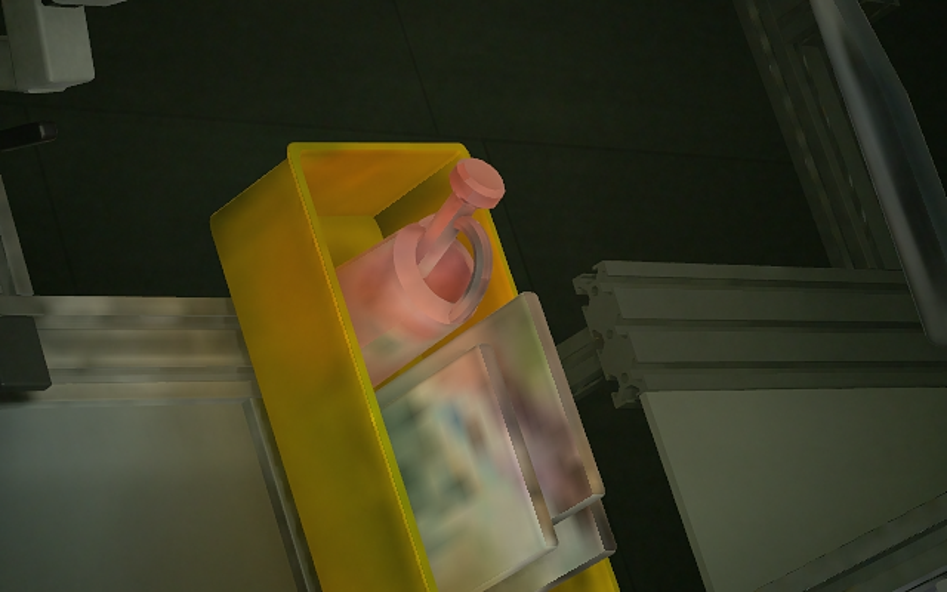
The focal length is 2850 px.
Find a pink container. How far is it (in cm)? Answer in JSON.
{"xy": [385, 289], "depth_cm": 149.7}
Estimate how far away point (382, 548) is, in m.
1.455
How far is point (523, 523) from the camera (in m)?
1.442
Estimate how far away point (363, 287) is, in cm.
150.8
